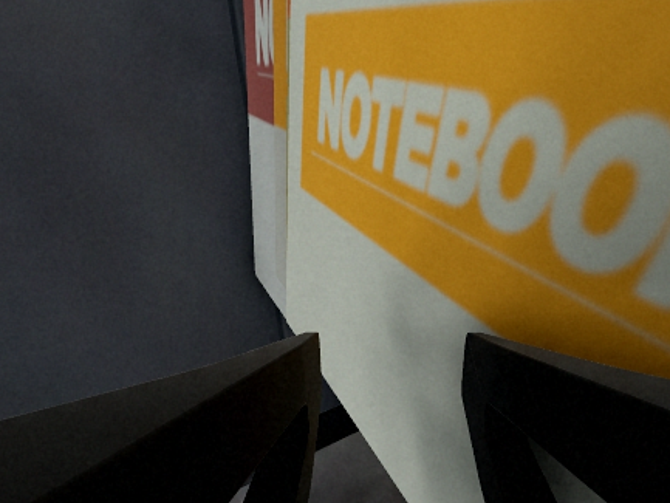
<question>Looking down the gripper's axis, how far ahead of the tips is the surface at (375, 249) in cm?</question>
<answer>2.9</answer>
<question>So if I just push forward from here, do I pass within 2.7 centimeters of the surface at (375, 249)? Reply YES or NO.</question>
<answer>YES</answer>
<question>side-to-side offset of the surface at (47, 370) from fingertips
[cm]</question>
<answer>left by 18.1</answer>
